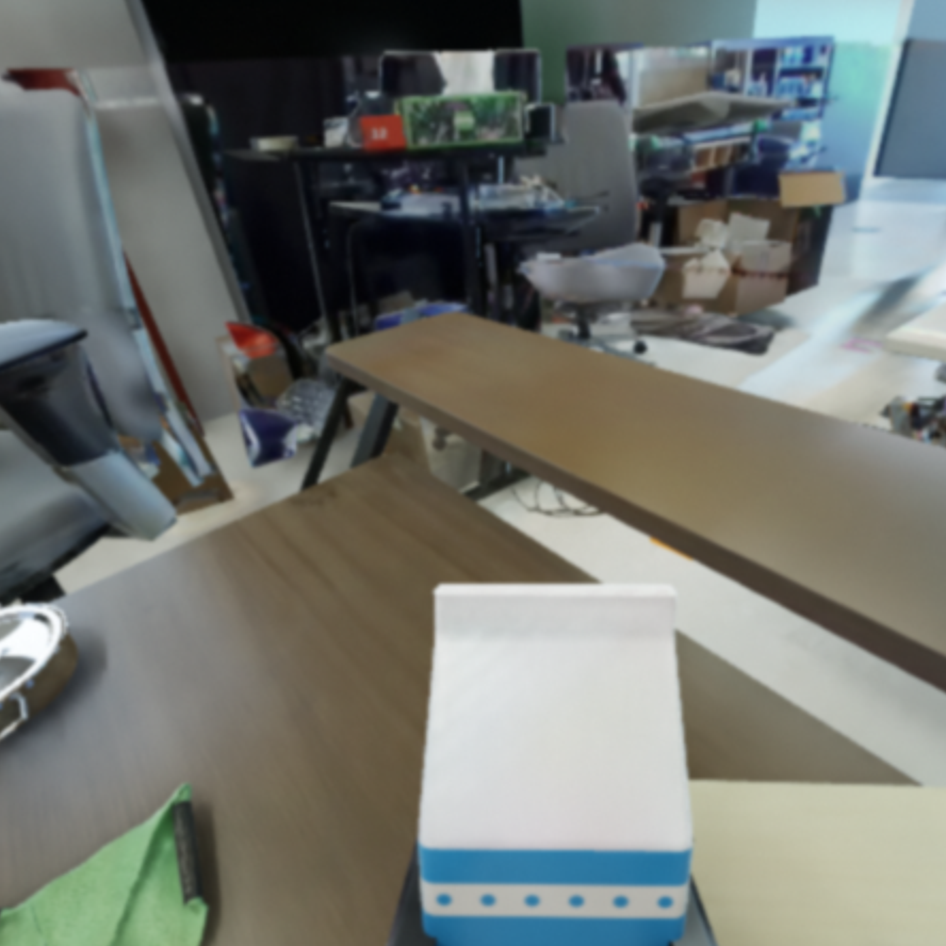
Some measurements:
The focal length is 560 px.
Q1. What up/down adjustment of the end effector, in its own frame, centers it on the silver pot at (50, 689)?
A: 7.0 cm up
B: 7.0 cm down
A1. B

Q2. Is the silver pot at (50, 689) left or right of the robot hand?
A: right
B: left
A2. B

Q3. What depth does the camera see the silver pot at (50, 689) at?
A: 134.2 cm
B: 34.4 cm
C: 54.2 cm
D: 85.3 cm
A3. B

